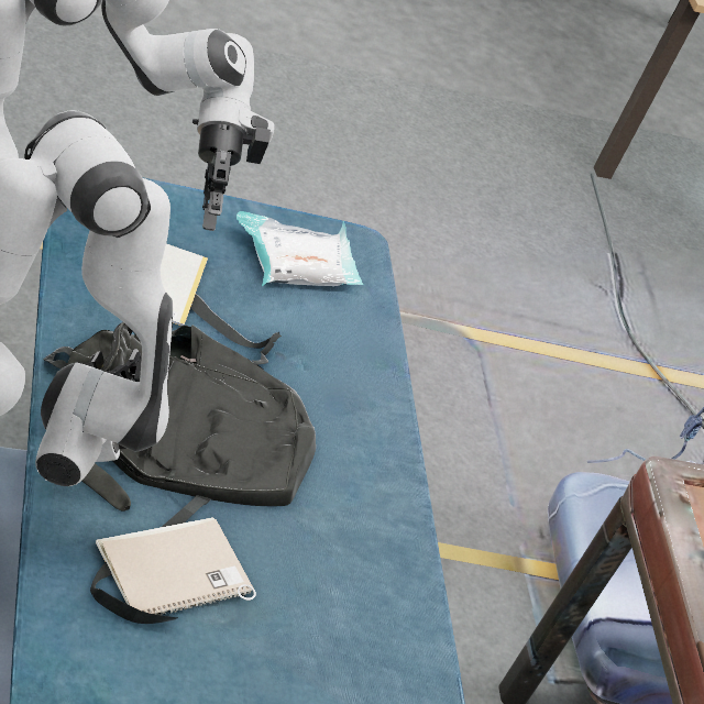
When you look at this photo, can you tell me which of the two, the spot at pixel (257, 468) or the spot at pixel (132, 211), is positioned farther away from the camera that took it?
The spot at pixel (257, 468)
In this picture, how far from the camera is the tan spiral notebook at pixel (141, 569)? (in centimetres) A rough figure will do. Spell it out.
Two hundred fifty-nine centimetres
Given the spot at pixel (454, 315) and the spot at pixel (167, 623), return the one closer to the camera.
The spot at pixel (167, 623)
As seen in the photo, which lies farther from the camera: the dark backpack at pixel (232, 448) or the spot at pixel (479, 547)?
The spot at pixel (479, 547)
distance from camera to the spot at pixel (138, 251)? (in centimetres) A rough figure will do. Spell it out.
Two hundred thirty-two centimetres
How far off is the spot at pixel (105, 276) from whoever took this picture? (in centimetres) A rough figure will do. Spell it out.
Two hundred thirty-four centimetres
